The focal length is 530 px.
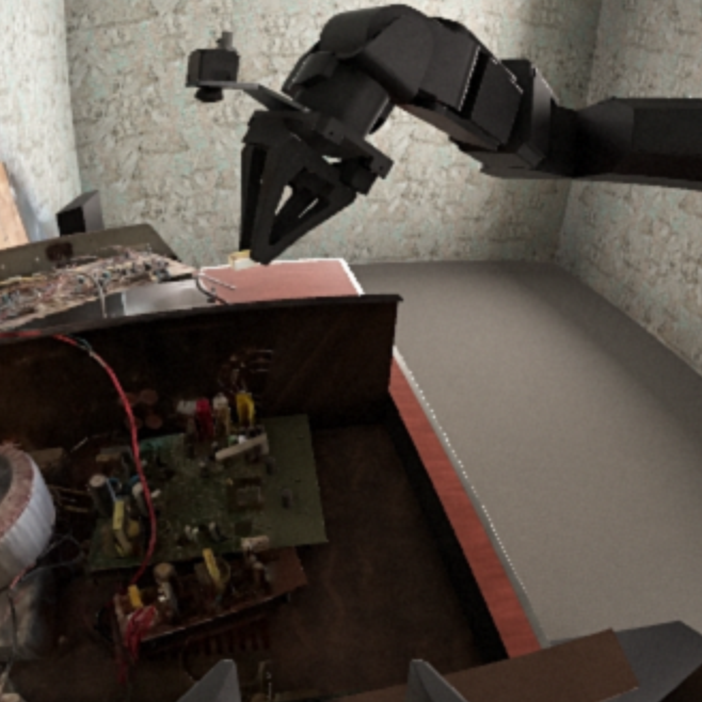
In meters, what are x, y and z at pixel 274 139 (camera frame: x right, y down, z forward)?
(-0.049, -0.140, 0.329)

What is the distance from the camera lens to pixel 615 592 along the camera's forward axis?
1.20 metres

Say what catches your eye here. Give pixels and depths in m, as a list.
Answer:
- large beige circuit board [5,304]: 0.541 m

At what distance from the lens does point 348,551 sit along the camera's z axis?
356 mm

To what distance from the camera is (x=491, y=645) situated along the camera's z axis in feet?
0.89

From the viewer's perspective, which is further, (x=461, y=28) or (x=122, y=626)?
(x=461, y=28)

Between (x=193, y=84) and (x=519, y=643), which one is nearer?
(x=193, y=84)

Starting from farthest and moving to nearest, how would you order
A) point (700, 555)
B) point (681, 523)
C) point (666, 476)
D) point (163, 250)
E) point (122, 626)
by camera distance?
point (666, 476) > point (681, 523) > point (700, 555) > point (163, 250) > point (122, 626)

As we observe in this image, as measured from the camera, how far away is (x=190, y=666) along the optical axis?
270mm

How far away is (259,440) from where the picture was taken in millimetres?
405

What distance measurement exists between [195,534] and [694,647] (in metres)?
1.06

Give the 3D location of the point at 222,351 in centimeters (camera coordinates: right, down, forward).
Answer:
(-10.1, -0.2, 41.3)

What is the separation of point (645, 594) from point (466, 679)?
1.40 m

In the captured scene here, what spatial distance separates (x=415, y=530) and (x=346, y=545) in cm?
5.4

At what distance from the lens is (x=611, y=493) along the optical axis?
1.54 m

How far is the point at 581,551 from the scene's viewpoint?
132.5 centimetres

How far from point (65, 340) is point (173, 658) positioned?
0.24 meters

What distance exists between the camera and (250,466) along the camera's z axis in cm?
40.0
